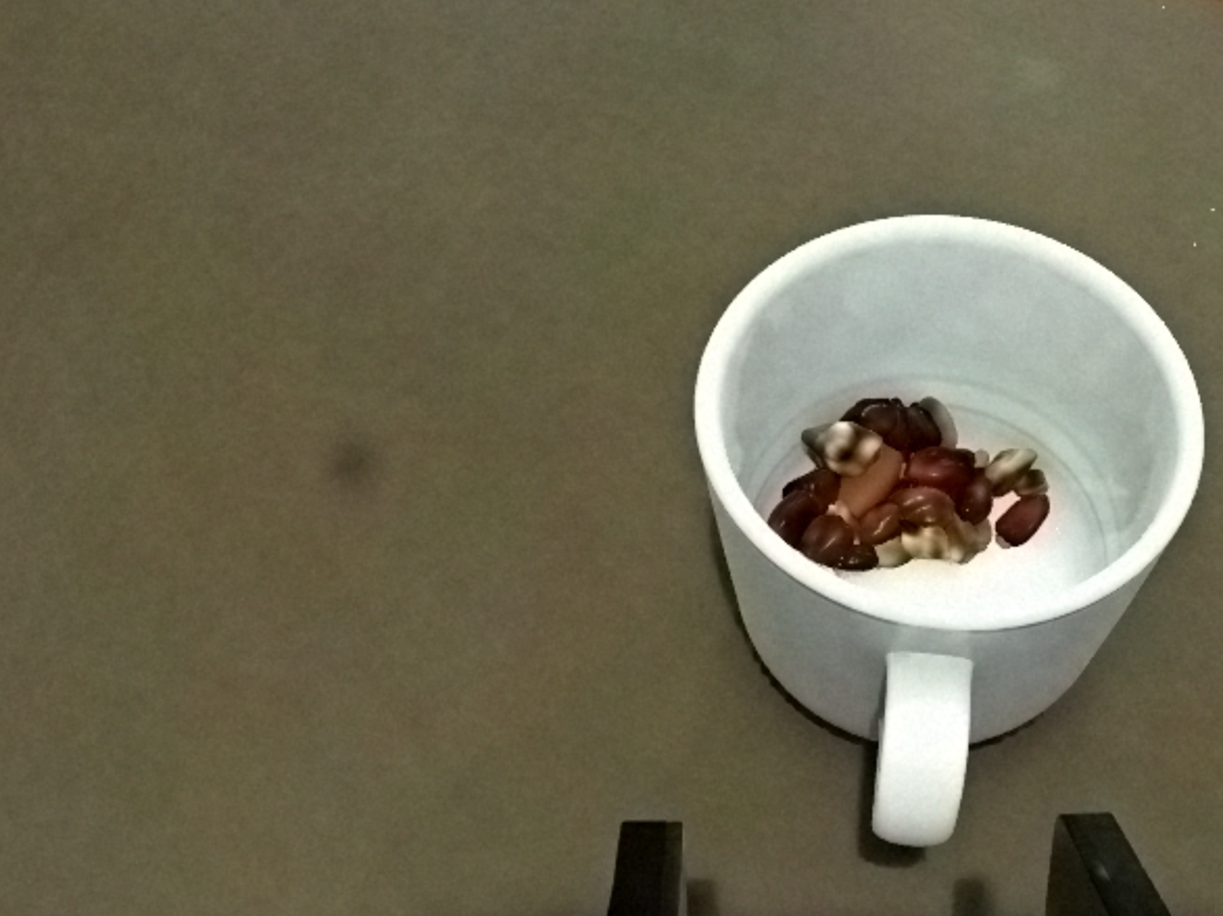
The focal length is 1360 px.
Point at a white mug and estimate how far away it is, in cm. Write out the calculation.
Location: (975, 316)
Edge pixels: (765, 663), (1090, 258)
Size in pixels = sqrt((1090 - 765)^2 + (663 - 258)^2) = 519 px
Actual size: about 9.9 cm
Distance from the camera = focal length * actual size / size in pixels = 1360 * 9.9 / 519 = 25.9 cm
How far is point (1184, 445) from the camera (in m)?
0.23
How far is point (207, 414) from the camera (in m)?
0.33
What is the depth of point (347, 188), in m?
0.38
